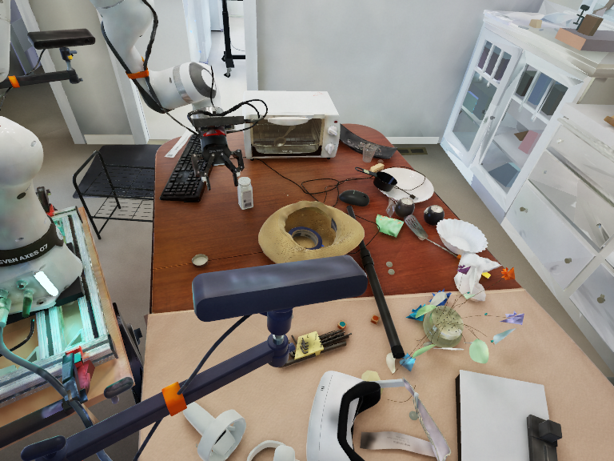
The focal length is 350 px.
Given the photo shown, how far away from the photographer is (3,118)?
539 mm

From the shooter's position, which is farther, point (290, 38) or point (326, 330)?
point (290, 38)

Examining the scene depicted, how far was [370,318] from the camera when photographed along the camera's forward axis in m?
0.908

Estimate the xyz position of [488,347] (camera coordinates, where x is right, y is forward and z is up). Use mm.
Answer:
(449, 869, -289)

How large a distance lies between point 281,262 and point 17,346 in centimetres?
55.1

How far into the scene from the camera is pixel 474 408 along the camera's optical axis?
726 mm

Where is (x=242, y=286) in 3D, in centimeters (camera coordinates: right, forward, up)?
(-5.9, 32.4, -5.1)

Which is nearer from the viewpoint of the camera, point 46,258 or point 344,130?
point 46,258

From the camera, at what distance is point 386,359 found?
0.791 m

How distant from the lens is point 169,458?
652 millimetres

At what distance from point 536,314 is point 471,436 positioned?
1.430 feet

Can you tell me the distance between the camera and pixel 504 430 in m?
0.703

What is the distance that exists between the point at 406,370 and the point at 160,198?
3.039 ft

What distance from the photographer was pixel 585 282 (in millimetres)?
1805

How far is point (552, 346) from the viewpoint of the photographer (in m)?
0.885

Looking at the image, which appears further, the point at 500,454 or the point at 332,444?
the point at 500,454

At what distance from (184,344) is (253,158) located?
0.800 meters
